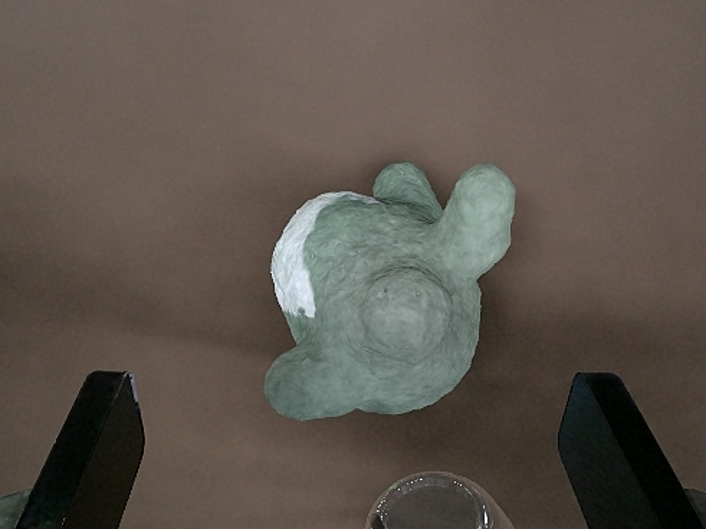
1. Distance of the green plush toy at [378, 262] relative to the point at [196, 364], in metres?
0.126 meters
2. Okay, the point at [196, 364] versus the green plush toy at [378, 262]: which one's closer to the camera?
the green plush toy at [378, 262]
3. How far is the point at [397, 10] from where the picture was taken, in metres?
0.228 meters
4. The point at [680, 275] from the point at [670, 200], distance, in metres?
0.034 meters
